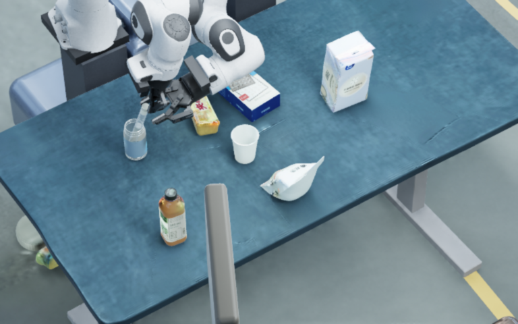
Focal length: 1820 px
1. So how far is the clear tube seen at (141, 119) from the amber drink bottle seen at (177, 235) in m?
Measured in 3D, the distance from the clear tube seen at (141, 119) to the amber drink bottle seen at (177, 235) is 0.32 metres.
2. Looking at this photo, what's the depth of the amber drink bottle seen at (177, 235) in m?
The photo places the amber drink bottle seen at (177, 235) at a depth of 4.59 metres.
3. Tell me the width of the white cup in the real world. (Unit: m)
For the white cup, the width is 0.06 metres.
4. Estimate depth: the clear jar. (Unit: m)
As far as I can tell, the clear jar is 4.77 metres from the camera.
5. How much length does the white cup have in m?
The real-world length of the white cup comes to approximately 0.10 metres.
